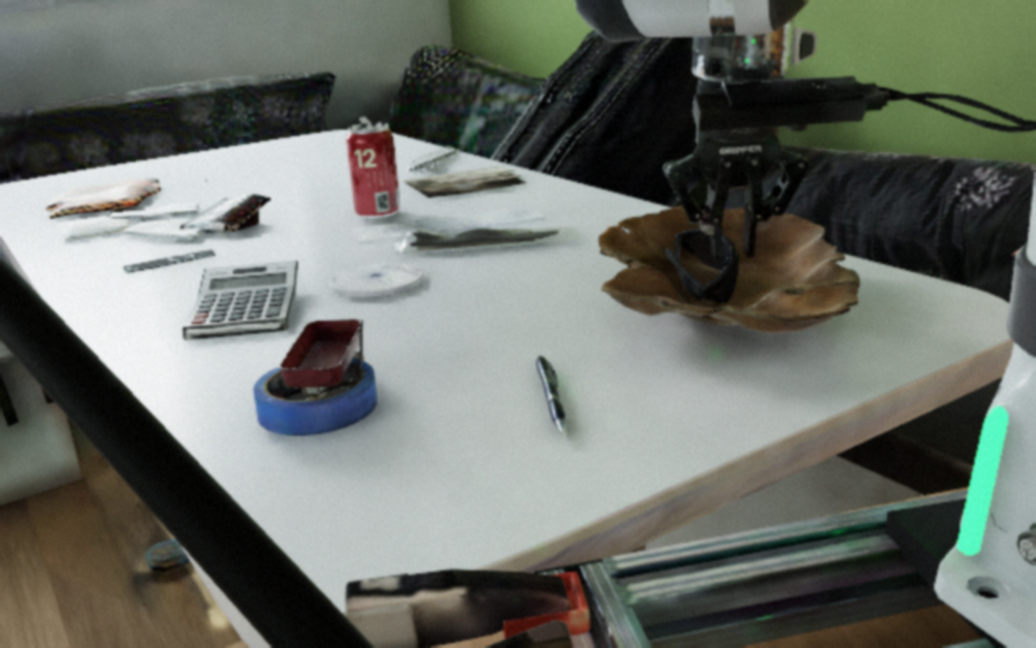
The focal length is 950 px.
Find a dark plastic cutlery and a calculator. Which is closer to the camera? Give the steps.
Dark plastic cutlery: at (423, 242), depth ≈ 114.6 cm
Calculator: at (222, 310), depth ≈ 96.0 cm
Compare the depths: 96.0 < 114.6
Answer: calculator
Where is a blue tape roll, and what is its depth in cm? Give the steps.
Position in the image: (274, 402)
Edge pixels: (255, 404), (377, 395)
Size in the image = sqrt((377 - 255)^2 + (404 - 395)^2) = 122 px
Actual size ≈ 9.3 cm
Distance from the camera = focal length * actual size / size in the image = 950 * 9.3 / 122 = 72.4 cm
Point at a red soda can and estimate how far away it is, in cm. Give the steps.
Position in the image: (379, 190)
Edge pixels: (366, 116), (379, 216)
Size in the image = sqrt((379 - 366)^2 + (216 - 116)^2) = 101 px
Actual size ≈ 13.9 cm
Distance from the camera = focal length * actual size / size in the image = 950 * 13.9 / 101 = 130.7 cm
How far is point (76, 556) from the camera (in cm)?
189.3
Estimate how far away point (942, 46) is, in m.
1.51
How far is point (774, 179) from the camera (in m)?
1.65
